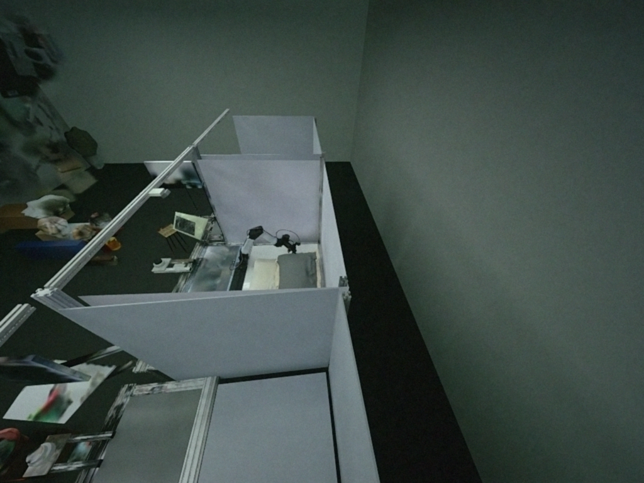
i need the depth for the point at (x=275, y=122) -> 2.71 m
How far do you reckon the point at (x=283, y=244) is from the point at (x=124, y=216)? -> 1.19 m
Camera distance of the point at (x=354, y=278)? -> 2.95 m
